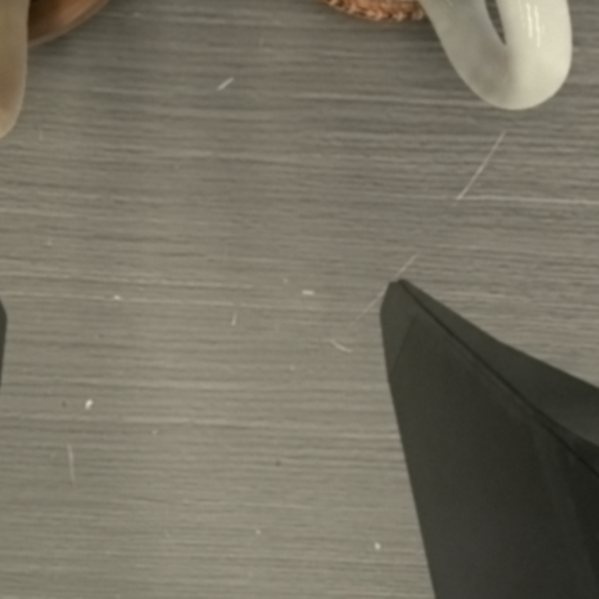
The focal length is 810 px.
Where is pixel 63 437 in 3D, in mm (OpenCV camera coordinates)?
(-90, 52, 299)

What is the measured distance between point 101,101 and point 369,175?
0.098 meters

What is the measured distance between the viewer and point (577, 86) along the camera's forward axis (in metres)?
0.294

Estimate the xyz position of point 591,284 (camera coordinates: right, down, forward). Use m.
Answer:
(0.106, -0.006, 0.309)

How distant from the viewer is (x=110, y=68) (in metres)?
0.275

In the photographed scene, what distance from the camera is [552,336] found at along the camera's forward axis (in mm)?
312

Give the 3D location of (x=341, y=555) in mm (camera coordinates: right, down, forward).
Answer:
(15, 100, 320)

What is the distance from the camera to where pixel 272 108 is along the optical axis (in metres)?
0.284

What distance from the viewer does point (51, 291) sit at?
28.8 cm

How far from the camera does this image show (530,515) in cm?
9.1

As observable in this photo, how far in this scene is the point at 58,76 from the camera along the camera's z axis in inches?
10.77

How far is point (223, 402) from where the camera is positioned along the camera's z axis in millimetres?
303

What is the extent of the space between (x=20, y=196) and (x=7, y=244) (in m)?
0.018

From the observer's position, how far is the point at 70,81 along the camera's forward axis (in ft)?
0.900
